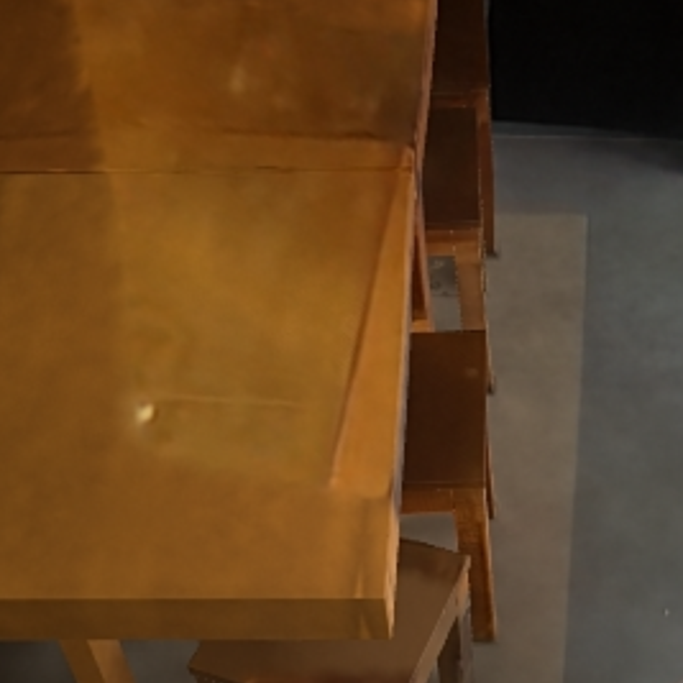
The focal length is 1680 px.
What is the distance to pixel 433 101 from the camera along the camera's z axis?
3.097m

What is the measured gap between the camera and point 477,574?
264.3cm

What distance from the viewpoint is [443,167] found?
9.567ft

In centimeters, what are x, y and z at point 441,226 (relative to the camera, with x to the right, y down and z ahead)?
(16.9, -19.4, 283.4)

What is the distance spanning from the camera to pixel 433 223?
9.285 ft

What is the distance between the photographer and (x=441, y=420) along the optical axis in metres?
2.538

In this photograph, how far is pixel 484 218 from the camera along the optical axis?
130.49 inches

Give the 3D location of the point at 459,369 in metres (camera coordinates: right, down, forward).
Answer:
(0.183, 0.044, 2.601)

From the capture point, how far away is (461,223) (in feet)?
9.279

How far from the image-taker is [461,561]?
236.5cm

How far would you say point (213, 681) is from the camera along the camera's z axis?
2304 millimetres
